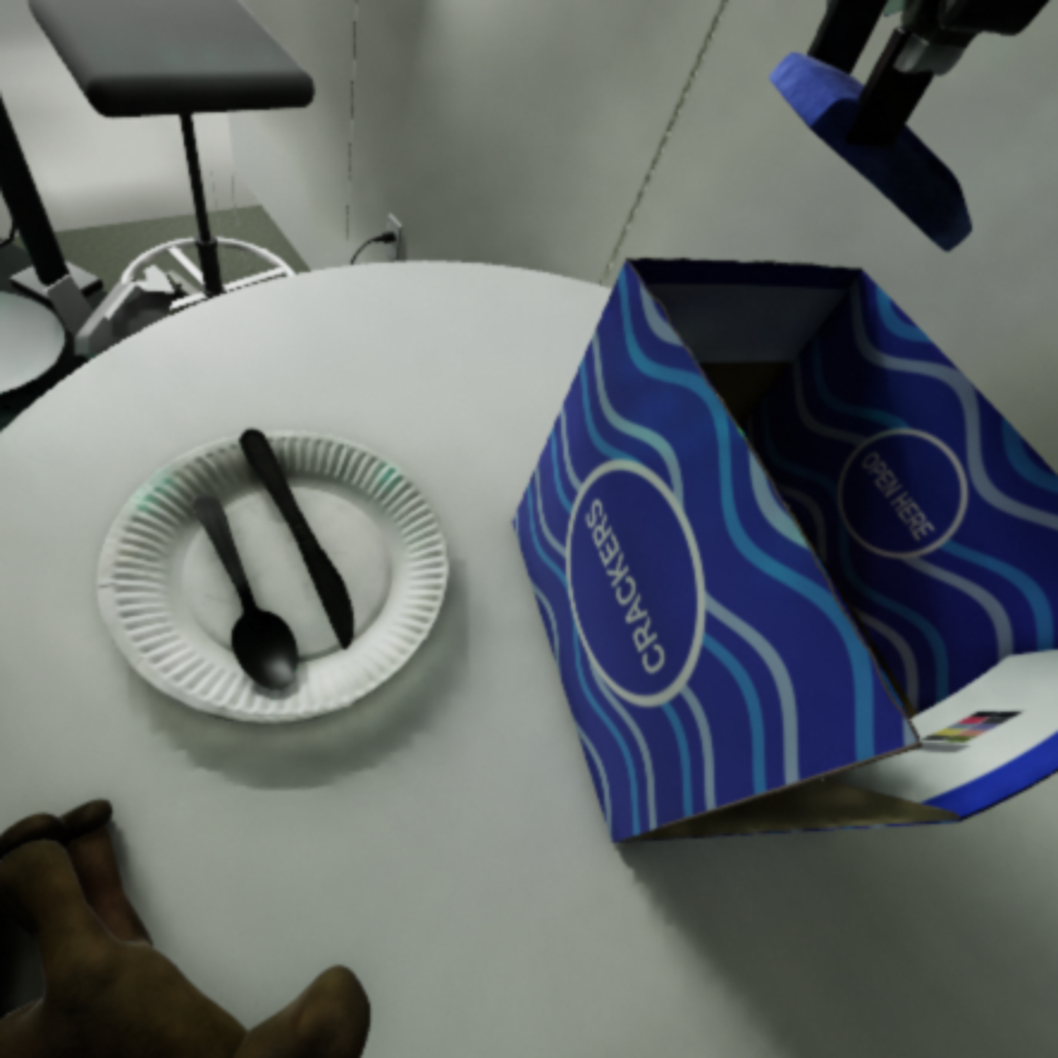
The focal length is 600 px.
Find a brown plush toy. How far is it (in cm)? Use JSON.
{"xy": [37, 870], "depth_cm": 26.6}
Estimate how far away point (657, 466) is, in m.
0.29
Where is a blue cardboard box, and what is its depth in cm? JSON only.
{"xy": [767, 529], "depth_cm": 23.5}
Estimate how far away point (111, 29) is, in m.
1.20
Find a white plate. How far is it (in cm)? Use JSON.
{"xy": [397, 538], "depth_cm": 45.1}
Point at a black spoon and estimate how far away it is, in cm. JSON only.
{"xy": [263, 650], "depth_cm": 38.7}
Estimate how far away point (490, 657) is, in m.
0.42
